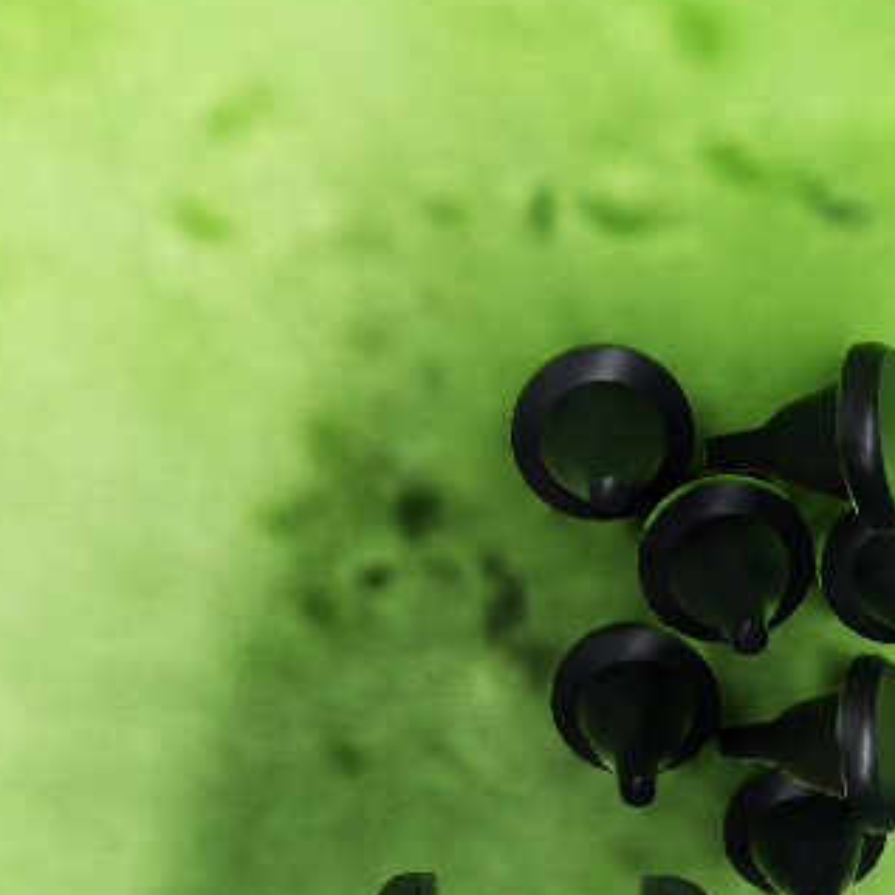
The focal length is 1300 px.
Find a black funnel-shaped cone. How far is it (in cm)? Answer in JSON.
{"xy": [656, 707], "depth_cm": 11.4}
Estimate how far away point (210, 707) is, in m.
0.125
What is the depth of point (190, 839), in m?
0.131
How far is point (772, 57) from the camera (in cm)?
10.2
